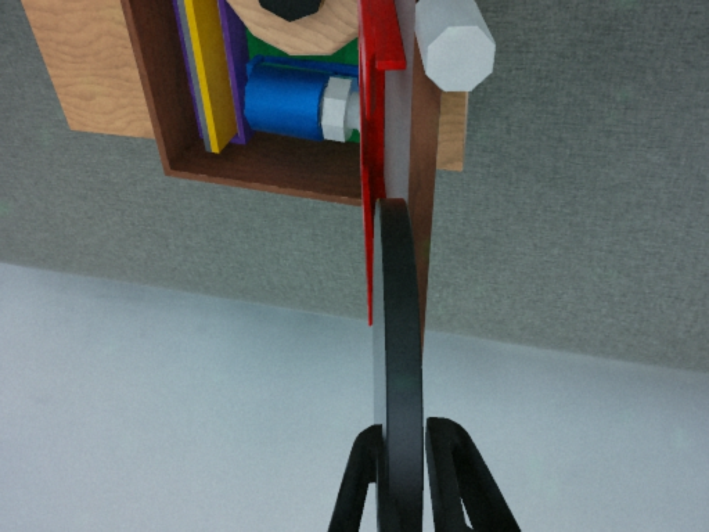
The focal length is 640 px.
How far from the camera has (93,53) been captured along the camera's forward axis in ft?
1.198

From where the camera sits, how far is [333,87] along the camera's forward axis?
0.903 ft

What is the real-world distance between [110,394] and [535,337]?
50.1cm

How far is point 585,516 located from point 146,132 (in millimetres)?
522

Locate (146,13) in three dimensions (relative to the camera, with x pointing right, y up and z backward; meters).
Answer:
(-0.085, 0.103, -0.261)

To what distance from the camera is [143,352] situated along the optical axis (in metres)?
0.811

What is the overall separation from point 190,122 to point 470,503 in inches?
10.18

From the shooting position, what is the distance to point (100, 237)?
620 mm

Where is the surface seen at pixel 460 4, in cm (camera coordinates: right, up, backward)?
(1.8, 4.4, -10.7)

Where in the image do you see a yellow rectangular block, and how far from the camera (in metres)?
[211,46], 0.275 metres

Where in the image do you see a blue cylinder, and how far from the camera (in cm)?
[280,90], 27.7 cm

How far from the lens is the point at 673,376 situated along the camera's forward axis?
2.402ft

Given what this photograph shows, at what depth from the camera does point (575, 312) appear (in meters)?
0.510

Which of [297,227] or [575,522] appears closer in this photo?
[297,227]

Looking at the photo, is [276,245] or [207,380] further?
[207,380]

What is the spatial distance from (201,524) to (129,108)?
42.6 cm

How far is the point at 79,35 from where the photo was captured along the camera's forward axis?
14.18 inches

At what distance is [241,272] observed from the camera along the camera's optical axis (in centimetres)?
59.5

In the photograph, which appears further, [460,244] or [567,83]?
[460,244]
